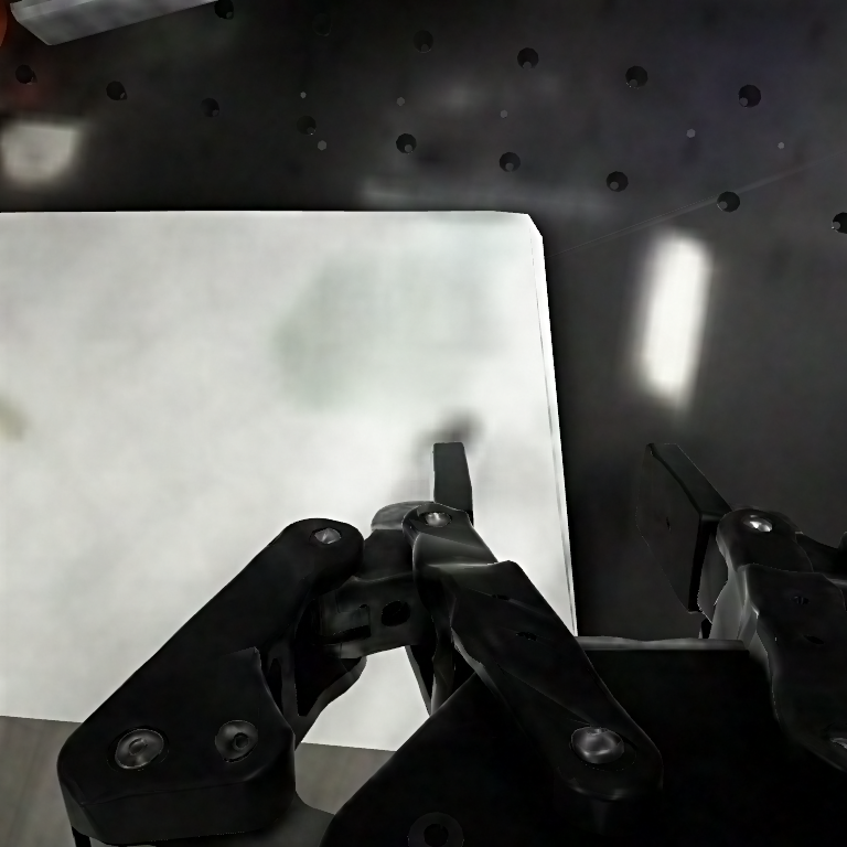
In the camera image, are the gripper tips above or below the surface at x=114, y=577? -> Above
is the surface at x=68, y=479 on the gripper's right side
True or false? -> False
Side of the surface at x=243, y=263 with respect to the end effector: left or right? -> left
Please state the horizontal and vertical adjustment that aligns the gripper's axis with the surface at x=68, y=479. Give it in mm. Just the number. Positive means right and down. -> [-129, 10]
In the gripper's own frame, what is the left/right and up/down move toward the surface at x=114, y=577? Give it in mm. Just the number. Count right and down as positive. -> [-116, 35]
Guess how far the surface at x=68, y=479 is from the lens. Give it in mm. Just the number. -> 197
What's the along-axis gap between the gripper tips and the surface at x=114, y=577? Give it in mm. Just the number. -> 12
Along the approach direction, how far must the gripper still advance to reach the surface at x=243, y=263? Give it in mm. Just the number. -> 38
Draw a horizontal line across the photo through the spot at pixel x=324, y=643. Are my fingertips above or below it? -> Above
